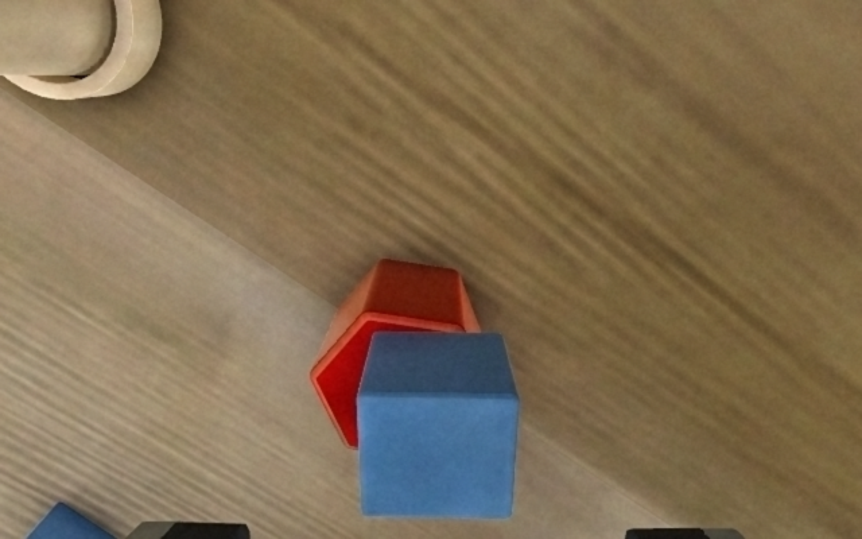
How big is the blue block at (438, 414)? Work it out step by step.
Physical size ≈ 3.7 cm
Edges: (438, 331), (438, 517)
Size in the image = 517 − 331 = 186 px
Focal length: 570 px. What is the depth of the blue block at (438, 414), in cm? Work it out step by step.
Depth = focal length × physical size / size in the image = 570 × 3.7 / 186 = 11.3 cm
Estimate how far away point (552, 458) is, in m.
0.19
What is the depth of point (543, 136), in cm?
15.1
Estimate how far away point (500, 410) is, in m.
0.10
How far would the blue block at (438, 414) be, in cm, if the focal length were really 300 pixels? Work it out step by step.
Depth = focal length × physical size / size in the image = 300 × 3.7 / 186 = 6.0 cm
